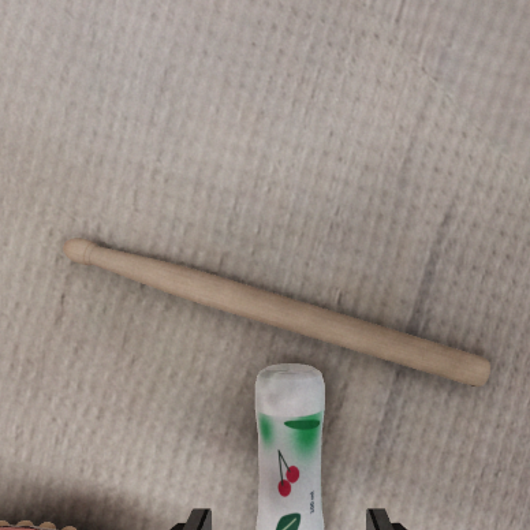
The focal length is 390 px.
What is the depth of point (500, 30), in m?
0.21
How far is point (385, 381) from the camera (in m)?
0.22
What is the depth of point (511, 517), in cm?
22.3
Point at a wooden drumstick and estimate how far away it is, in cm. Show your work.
Position in the image: (273, 308)
Edges: (64, 245), (488, 375)
Size in the image = √((488 − 64)² + (375 − 245)²) = 443 px
Physical size ≈ 23.0 cm
Distance from the camera = focal length × physical size ÷ size in the image = 390 × 23.0 ÷ 443 = 20.2 cm
